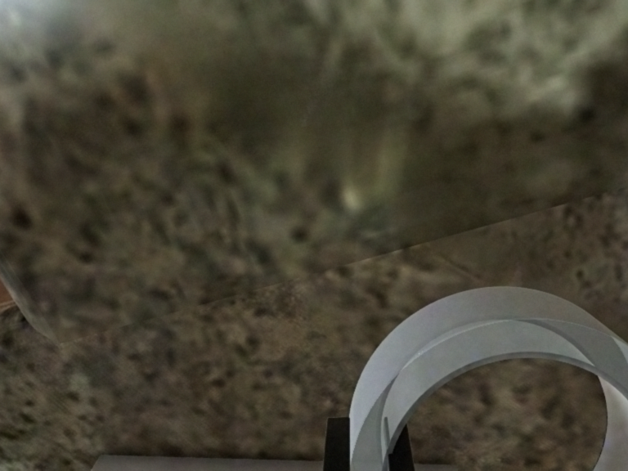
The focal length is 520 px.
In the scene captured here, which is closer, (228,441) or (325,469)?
(325,469)

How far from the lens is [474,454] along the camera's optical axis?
0.755ft

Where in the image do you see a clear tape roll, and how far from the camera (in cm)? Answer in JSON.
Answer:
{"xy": [383, 399], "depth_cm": 14.0}

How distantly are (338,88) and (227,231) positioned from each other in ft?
0.219

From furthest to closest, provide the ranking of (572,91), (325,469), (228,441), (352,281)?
(228,441), (352,281), (572,91), (325,469)

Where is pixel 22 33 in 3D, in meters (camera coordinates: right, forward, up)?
(-0.093, 0.174, 0.065)

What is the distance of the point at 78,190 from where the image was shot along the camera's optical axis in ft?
0.639

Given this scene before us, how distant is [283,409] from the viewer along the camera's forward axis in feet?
0.748

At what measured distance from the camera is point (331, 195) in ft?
0.614

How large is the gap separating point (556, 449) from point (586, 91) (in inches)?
6.18

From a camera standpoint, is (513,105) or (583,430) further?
(583,430)

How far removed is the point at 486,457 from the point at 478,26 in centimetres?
18.3

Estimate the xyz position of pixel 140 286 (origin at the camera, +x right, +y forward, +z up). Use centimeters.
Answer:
(-6.8, 20.9, -2.0)

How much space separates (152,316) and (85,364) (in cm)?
4.0

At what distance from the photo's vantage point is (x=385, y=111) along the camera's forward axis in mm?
174

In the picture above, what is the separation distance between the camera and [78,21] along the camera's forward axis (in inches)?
6.74

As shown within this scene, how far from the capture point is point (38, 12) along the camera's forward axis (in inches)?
6.75

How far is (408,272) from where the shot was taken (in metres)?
0.197
